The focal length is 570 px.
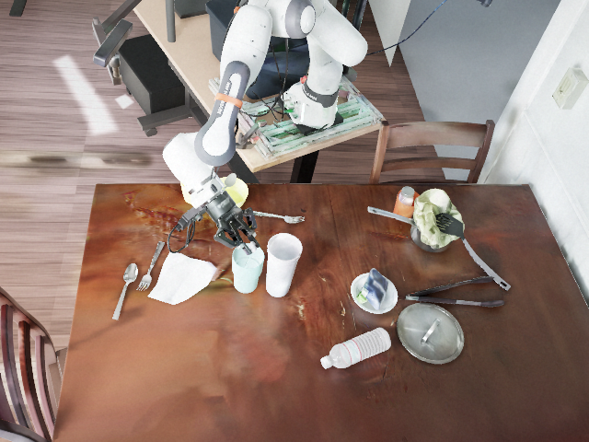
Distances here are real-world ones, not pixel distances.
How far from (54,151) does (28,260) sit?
0.667 m

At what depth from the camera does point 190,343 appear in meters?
1.517

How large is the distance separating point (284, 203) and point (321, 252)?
22.3cm

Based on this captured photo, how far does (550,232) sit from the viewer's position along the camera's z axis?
1934 mm

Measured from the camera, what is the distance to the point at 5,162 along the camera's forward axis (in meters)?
2.801

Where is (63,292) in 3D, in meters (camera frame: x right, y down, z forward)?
(-0.971, 0.299, 2.400)

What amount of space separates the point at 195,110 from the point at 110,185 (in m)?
1.293

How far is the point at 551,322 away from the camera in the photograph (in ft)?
5.586

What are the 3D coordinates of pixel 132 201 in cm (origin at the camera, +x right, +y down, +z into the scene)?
(-50.7, -6.2, 179.7)

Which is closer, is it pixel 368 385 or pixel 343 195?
pixel 368 385

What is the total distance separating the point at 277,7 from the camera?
1473 millimetres

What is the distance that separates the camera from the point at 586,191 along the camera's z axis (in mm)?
1810

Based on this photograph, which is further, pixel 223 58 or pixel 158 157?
pixel 158 157

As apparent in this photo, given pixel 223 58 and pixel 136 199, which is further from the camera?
pixel 136 199

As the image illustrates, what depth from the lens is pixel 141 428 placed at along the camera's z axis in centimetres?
136.5

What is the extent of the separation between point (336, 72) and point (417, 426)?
3.635ft

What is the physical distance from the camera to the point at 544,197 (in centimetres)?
202.2
